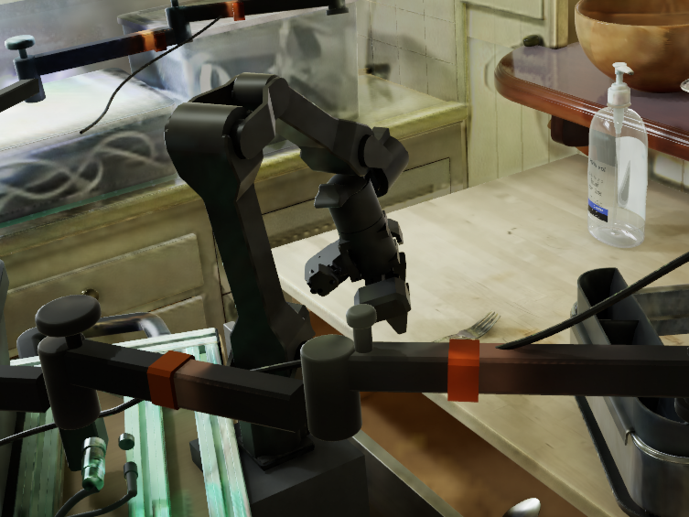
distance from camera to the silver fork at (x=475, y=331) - 1.41 m
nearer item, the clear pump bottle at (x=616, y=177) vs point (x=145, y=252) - the clear pump bottle at (x=616, y=177)
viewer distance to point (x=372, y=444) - 1.26 m
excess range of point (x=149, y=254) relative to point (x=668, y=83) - 0.33 m
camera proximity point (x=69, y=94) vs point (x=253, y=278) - point (x=253, y=278)
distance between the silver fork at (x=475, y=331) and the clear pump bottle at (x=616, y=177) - 0.33 m
